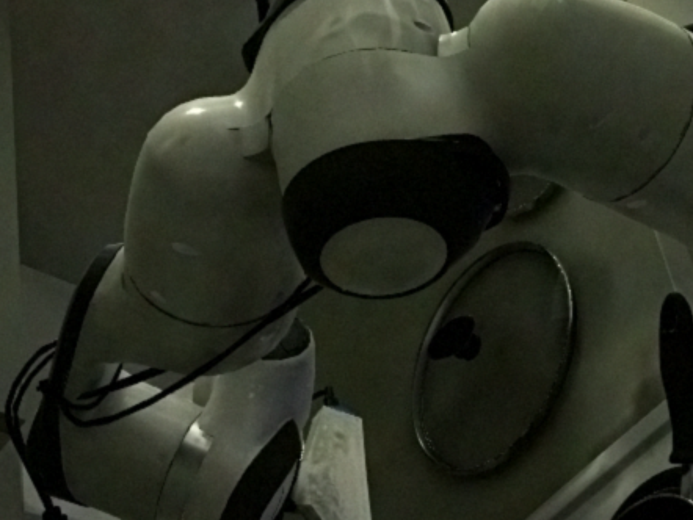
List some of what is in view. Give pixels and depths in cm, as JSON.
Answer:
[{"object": "glass lid", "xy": [491, 332], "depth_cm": 186.9}]

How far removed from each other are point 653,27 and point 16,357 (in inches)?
28.50

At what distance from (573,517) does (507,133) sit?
0.730m

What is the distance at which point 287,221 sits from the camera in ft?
3.528

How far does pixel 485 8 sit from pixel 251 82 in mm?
146

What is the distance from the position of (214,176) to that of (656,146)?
0.801 ft

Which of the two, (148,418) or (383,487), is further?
(383,487)

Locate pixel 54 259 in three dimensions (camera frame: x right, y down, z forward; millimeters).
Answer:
(-325, -1, 2245)

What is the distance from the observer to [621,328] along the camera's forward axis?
176.9 centimetres

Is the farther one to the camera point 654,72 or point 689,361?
point 689,361

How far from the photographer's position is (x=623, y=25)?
108.3cm

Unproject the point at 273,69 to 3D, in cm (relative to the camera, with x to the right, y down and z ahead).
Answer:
(-4.1, -10.6, 113.0)

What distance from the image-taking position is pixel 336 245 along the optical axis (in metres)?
1.055

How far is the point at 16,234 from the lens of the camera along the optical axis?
1.742 m

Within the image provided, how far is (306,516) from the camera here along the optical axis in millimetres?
1546

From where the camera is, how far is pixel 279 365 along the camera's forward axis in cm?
140.7

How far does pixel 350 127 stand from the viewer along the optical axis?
1.061m

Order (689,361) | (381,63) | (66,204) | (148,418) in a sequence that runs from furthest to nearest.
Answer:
1. (66,204)
2. (689,361)
3. (148,418)
4. (381,63)
